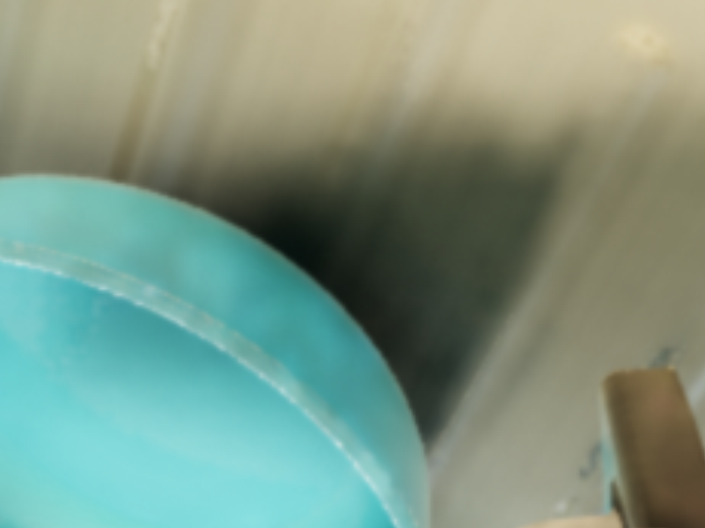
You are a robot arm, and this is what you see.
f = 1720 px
The blue bowl at pixel (114, 437) or the spot at pixel (520, 221): which one is nearer the camera?
=> spot at pixel (520, 221)
The spot at pixel (532, 65) or the spot at pixel (697, 444): which one is nearer the camera?
=> spot at pixel (697, 444)
Can you tell how far the spot at pixel (285, 102) is from the camera? I need it in mm. Just the number.
=> 246
Estimate the camera's range to the spot at pixel (41, 62). I need it in mm. Just the number.
=> 255
What's the camera's distance to the spot at pixel (212, 160)? I need it in mm. Just the number.
=> 257
Is the spot at pixel (154, 151) less than 360mm out from the lens? Write 1 for yes and 0 for no.
=> 1
How far is the spot at pixel (154, 151) to the blue bowl at pixel (114, 437)? I need it in mm. Just the number.
=> 62
